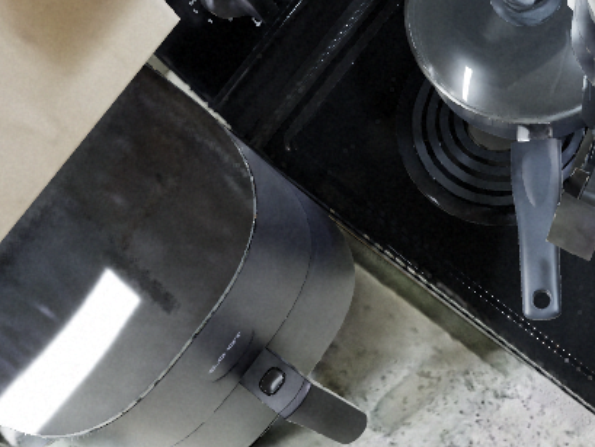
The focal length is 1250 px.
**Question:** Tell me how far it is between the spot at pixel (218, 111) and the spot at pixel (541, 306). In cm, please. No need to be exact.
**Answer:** about 31 cm

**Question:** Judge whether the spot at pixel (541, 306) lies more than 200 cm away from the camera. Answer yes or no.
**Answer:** no

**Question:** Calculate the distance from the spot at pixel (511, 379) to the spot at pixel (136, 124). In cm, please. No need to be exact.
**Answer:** about 40 cm

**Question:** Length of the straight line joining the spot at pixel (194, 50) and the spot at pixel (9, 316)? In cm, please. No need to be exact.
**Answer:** about 23 cm

